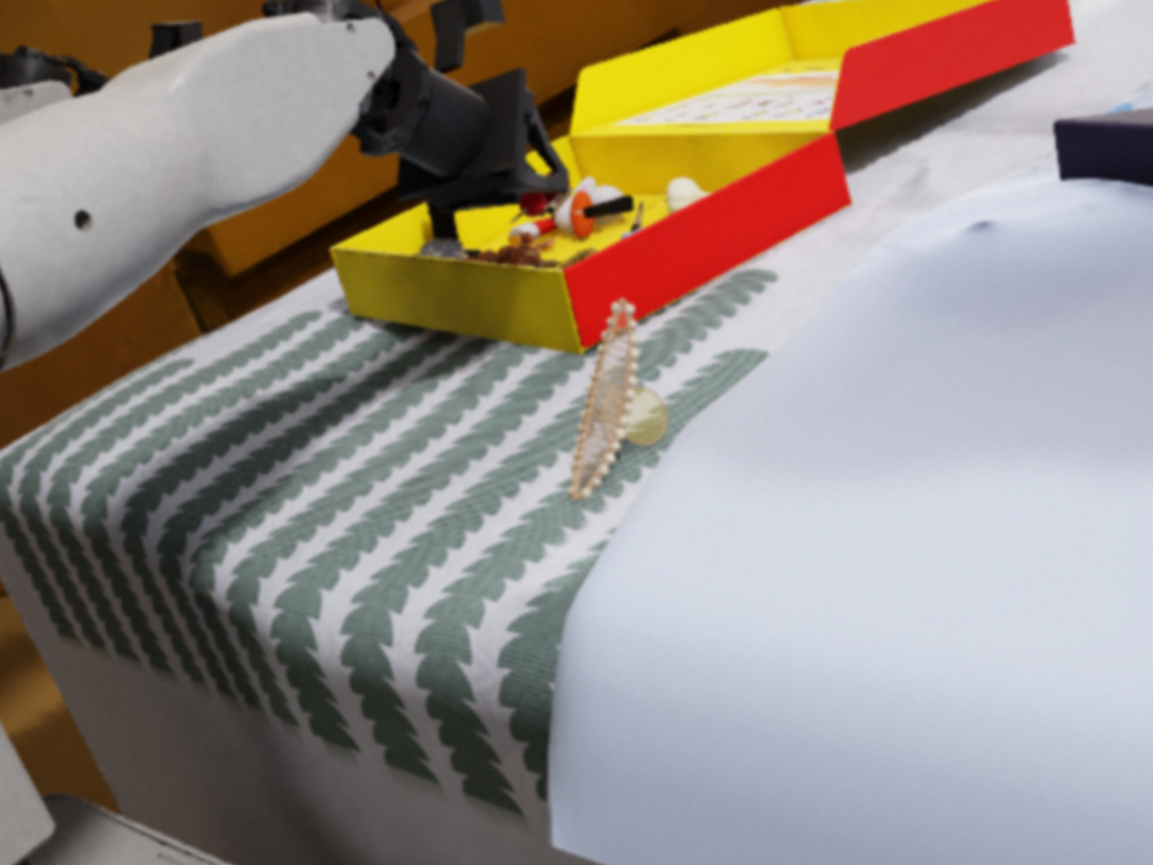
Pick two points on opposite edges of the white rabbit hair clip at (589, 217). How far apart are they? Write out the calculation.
Real size: about 5.4 cm
Edge pixels: (575, 234), (615, 186)
Apparent size = sqrt((615 - 575)^2 + (234 - 186)^2) = 62 px
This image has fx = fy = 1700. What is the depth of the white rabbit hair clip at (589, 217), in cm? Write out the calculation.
Distance from the camera = focal length * real size / apparent size = 1700 * 5.4 / 62 = 148.1 cm
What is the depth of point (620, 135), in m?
1.455
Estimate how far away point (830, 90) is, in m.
1.416
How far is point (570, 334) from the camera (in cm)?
114.3
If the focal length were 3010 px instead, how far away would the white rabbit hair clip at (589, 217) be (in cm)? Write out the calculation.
Distance from the camera = focal length * real size / apparent size = 3010 * 5.4 / 62 = 262.2 cm
